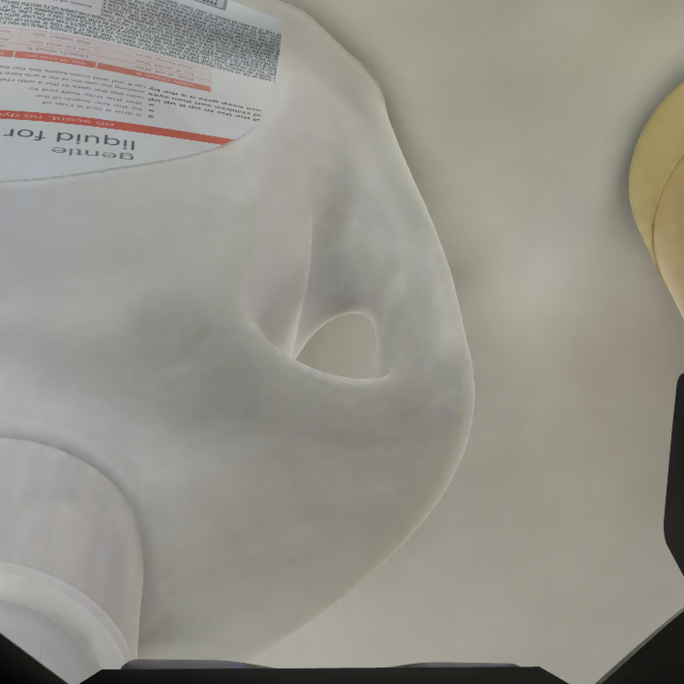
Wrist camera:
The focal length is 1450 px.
viewer distance to the point at (667, 21) (mm) = 499
estimated depth of the point at (274, 115) (mm) = 396
which farther the point at (436, 607) vs the point at (70, 463) = point at (436, 607)
